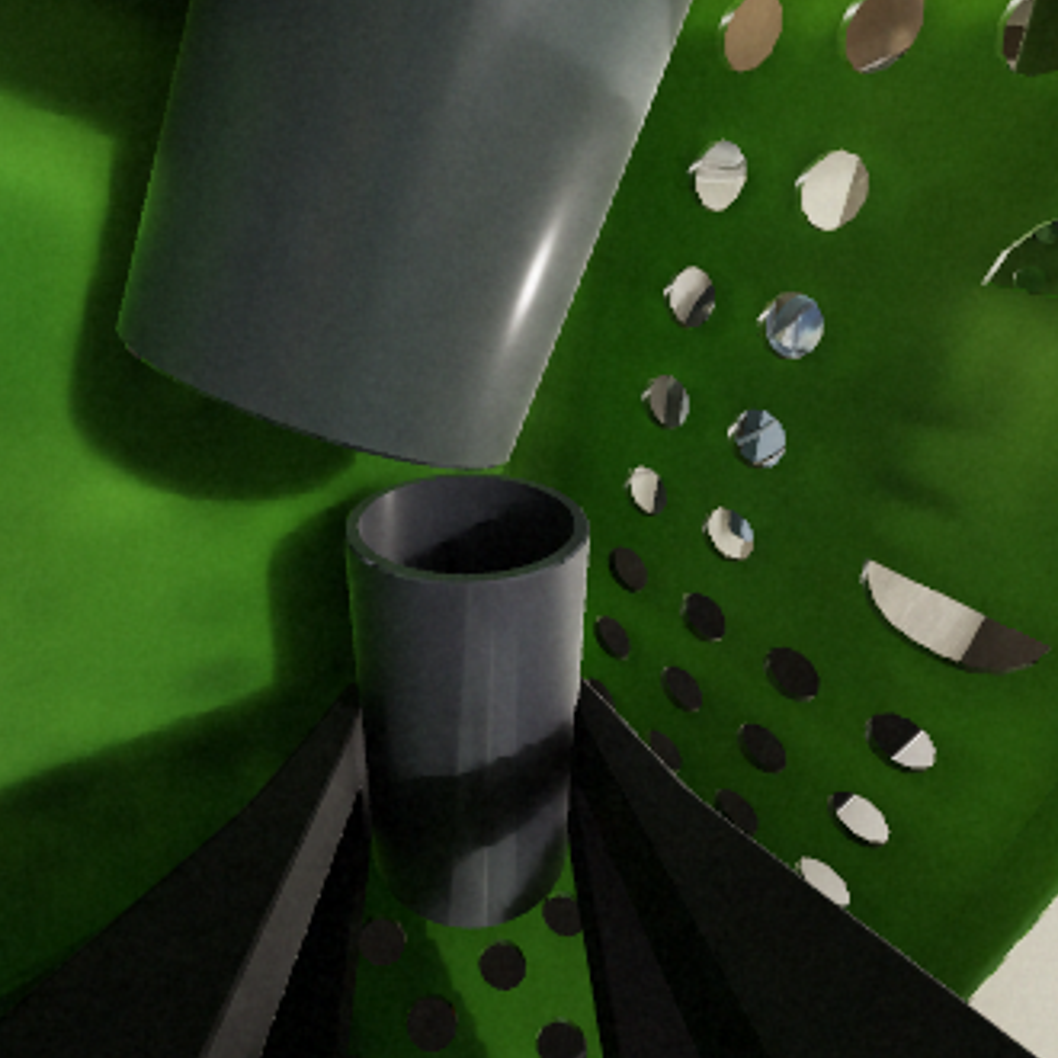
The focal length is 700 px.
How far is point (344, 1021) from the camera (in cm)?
8.2
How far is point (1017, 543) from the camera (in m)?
0.071
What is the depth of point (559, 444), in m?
0.120
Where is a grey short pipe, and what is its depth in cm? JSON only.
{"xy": [437, 588], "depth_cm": 7.4}
